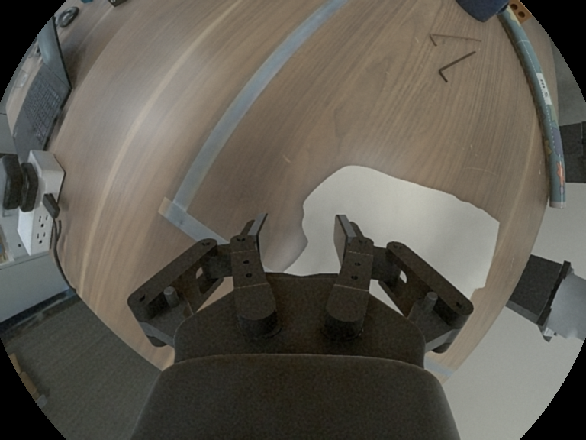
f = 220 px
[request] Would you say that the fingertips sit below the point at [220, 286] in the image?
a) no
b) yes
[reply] a
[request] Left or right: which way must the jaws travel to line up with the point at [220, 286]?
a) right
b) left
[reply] b
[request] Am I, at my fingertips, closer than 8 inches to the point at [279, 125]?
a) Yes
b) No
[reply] a
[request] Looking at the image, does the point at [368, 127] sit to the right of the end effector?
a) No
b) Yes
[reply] b
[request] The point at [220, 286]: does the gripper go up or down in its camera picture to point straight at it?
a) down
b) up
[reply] a
